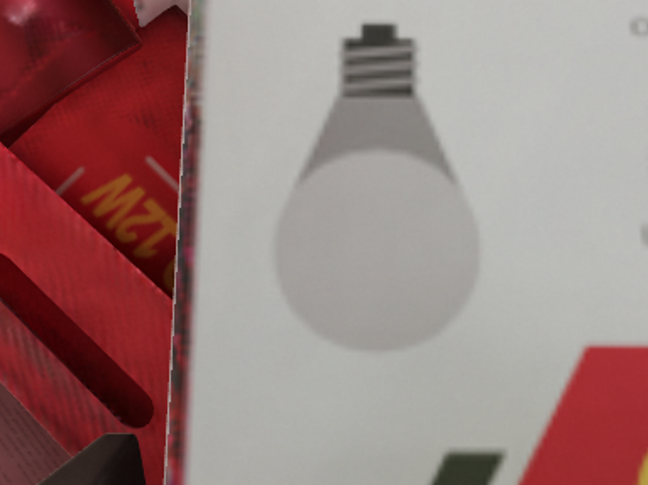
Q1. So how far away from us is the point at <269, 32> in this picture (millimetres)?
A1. 75 millimetres

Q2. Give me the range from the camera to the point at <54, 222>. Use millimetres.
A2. 131 millimetres

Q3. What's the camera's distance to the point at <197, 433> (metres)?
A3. 0.069 metres

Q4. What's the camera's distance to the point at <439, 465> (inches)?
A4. 2.7 inches

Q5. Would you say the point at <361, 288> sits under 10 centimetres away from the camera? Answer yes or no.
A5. yes

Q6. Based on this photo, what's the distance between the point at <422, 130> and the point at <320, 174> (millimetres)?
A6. 9 millimetres

